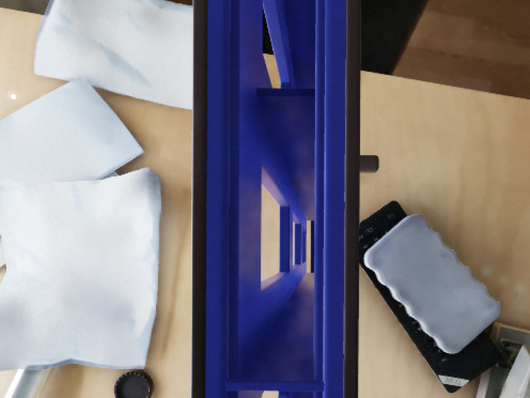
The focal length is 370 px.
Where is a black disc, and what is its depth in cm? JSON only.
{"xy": [127, 385], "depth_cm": 31.6}
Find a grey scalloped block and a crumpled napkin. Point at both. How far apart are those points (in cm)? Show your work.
Grey scalloped block: at (454, 306), depth ~ 28.1 cm
Crumpled napkin: at (60, 257), depth ~ 30.1 cm
Offset across the image ~ 31.8 cm
Depth offset = 30.1 - 28.1 = 2.0 cm
Straight-line distance = sqrt(offset across the image**2 + depth offset**2) = sqrt(31.8**2 + 2.0**2) = 31.9 cm
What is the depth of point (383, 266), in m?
0.279
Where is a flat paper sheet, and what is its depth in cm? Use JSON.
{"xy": [48, 146], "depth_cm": 30.4}
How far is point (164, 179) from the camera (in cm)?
31.9
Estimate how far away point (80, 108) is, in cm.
30.4
